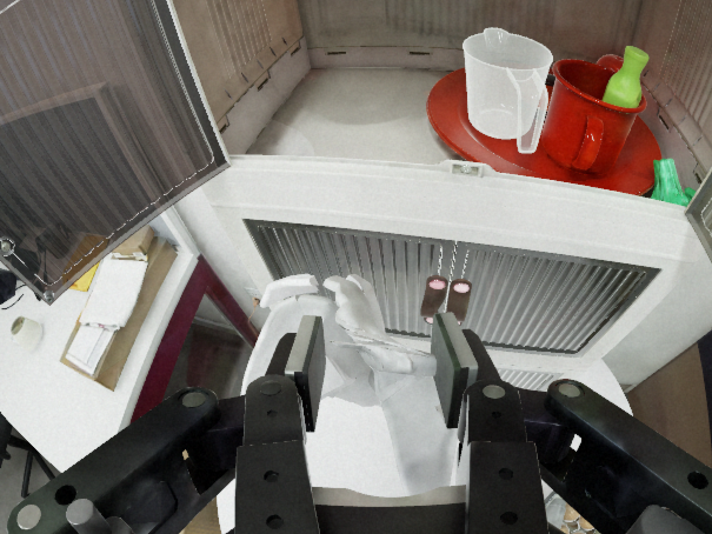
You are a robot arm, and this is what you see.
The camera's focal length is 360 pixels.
Query: Looking at the gripper, is the red enamel mug @ (574, 134) off to its left or its right?
[A] left [B] right
Result: B
Query: Give the two-axis move, ignoring depth, that centers the gripper on the clear plastic measuring cup.
[A] left by 11.0 cm, down by 11.4 cm [B] right by 11.0 cm, down by 11.4 cm [C] right by 11.0 cm, up by 11.4 cm [D] left by 11.0 cm, up by 11.4 cm
Result: C
Query: how far sideways is the green bottle @ (625, 82) from the tool tip
[A] left by 19.9 cm [B] right by 19.9 cm
Result: B
Query: Approach-axis distance from fingertips to the green bottle @ (625, 82), please.
[A] 14.2 cm [B] 30.4 cm [C] 6.7 cm [D] 3.1 cm
Result: A
Query: Which direction along the image's vertical axis must the gripper shift to point at the green bottle @ (625, 82)?
[A] down [B] up
Result: B
Query: Camera-to-red enamel mug @ (574, 134) range?
[A] 26.3 cm [B] 36.9 cm [C] 18.8 cm
Result: A
